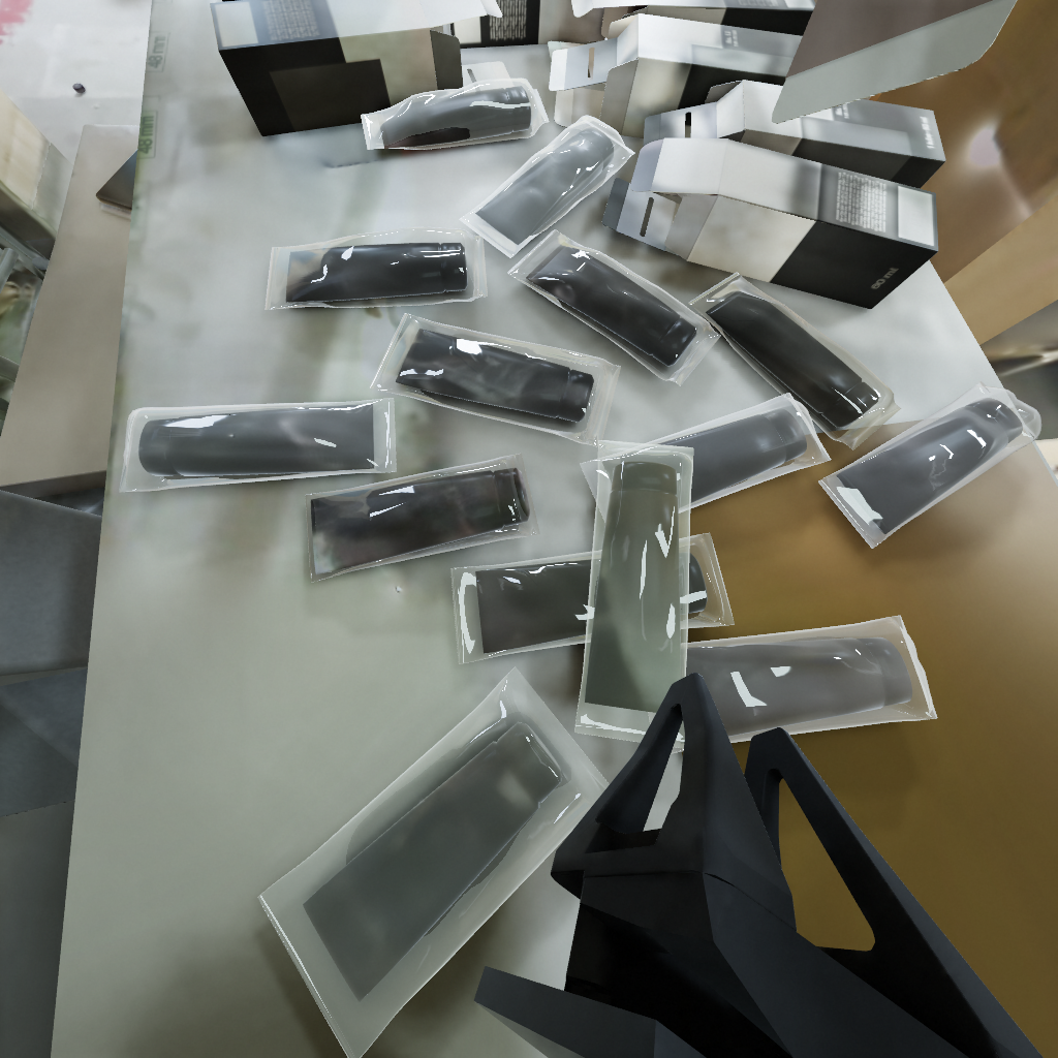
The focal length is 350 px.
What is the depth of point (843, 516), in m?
0.251
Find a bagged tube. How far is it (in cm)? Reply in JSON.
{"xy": [634, 649], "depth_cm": 18.1}
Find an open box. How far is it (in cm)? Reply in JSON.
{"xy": [873, 229], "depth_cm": 25.8}
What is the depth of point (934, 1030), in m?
0.072
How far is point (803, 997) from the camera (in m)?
0.062
